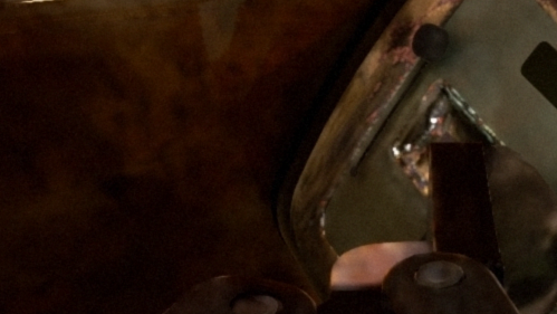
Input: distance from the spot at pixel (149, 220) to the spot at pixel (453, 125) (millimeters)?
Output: 132 millimeters.
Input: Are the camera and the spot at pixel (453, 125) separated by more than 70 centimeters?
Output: No.
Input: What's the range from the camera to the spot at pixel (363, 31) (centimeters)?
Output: 41.0 centimeters.
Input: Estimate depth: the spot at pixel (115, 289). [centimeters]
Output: 45.8 centimeters.
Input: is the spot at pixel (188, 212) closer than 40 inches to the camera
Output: Yes.
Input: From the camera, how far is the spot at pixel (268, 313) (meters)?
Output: 0.118 meters.
